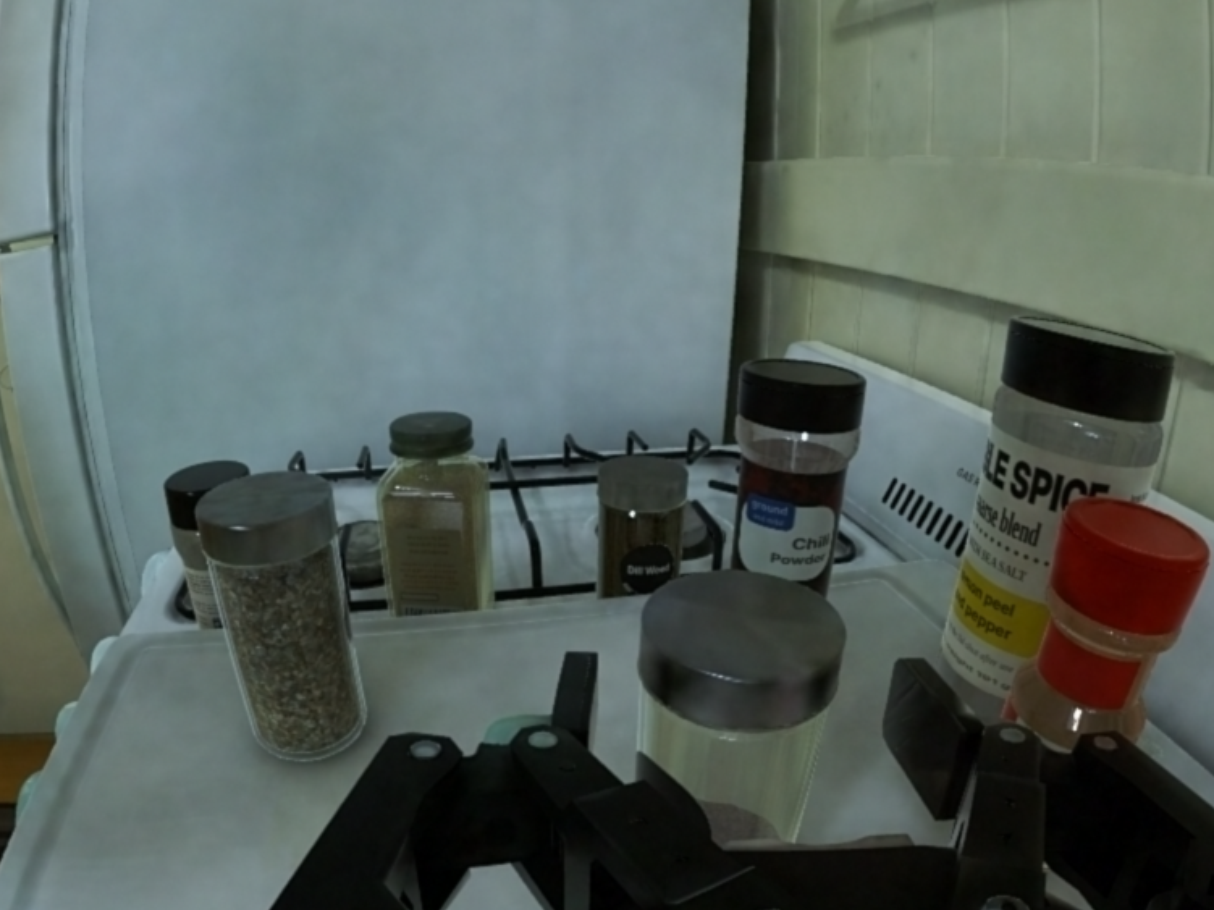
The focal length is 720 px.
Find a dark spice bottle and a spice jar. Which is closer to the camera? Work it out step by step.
Dark spice bottle: pixel (802, 477), depth ≈ 25.7 cm
Spice jar: pixel (282, 605), depth ≈ 19.5 cm
Depths: 19.5 < 25.7
Answer: spice jar
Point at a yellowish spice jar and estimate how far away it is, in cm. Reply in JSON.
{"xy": [419, 572], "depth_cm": 34.5}
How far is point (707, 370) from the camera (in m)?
0.72
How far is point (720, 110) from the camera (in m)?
0.62
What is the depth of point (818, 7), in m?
0.58
